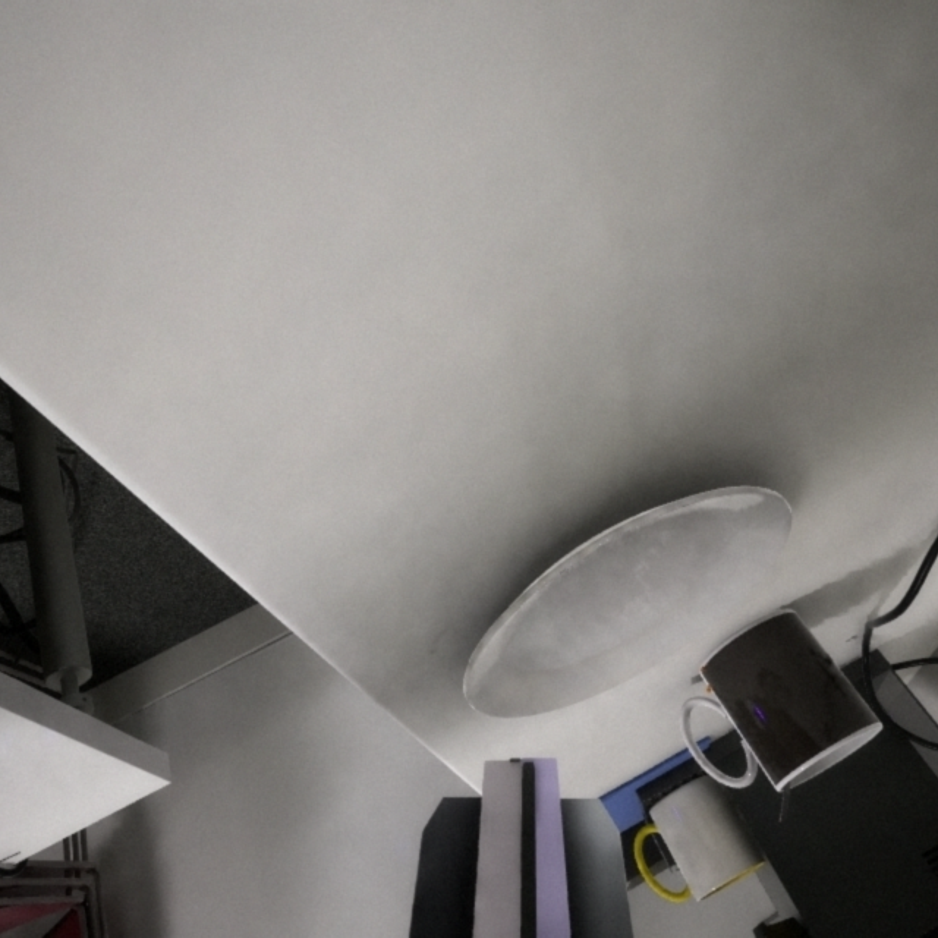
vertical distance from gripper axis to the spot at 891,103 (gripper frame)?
Nudge it 7.1 cm up.
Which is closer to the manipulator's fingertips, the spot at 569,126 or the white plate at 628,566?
The spot at 569,126.
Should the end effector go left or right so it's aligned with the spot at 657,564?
Right, I think.
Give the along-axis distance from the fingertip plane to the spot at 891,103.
18.8 cm or so.
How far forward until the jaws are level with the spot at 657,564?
Still 25.5 cm.
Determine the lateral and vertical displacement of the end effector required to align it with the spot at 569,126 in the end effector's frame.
It's 1.3 cm right and 7.0 cm up in the gripper's frame.
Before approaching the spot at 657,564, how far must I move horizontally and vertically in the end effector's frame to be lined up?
Aligning the claw with the spot at 657,564 in the end effector's frame takes 7.4 cm right and 15.2 cm down.
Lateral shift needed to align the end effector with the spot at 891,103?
Just about 11.2 cm right.
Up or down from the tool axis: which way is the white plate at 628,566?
Move down.
